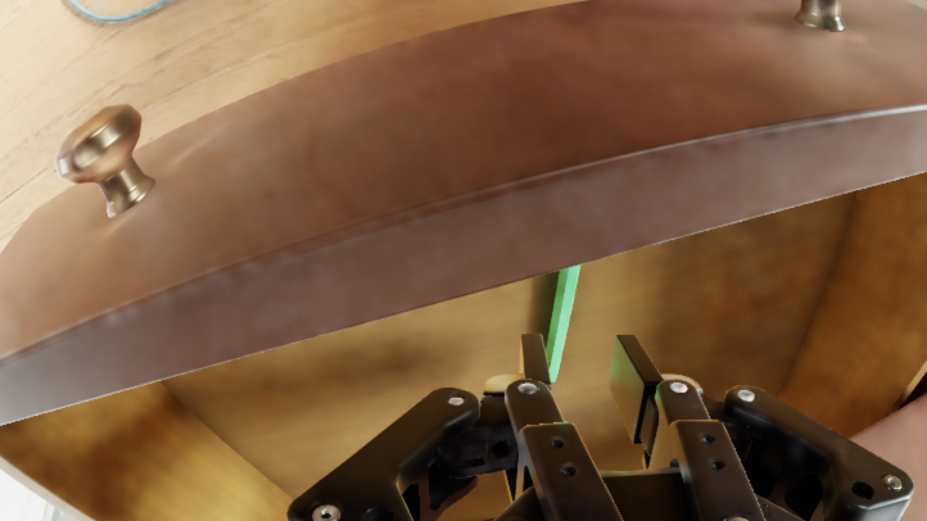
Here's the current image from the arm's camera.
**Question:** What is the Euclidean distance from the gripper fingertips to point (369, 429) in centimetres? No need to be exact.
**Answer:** approx. 12 centimeters

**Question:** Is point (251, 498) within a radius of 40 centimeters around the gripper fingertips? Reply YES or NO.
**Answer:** YES

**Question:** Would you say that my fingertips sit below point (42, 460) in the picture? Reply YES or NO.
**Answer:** NO

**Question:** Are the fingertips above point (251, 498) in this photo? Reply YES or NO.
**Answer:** YES

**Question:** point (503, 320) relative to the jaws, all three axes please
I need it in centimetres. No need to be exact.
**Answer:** left 3 centimeters / up 0 centimeters / forward 3 centimeters

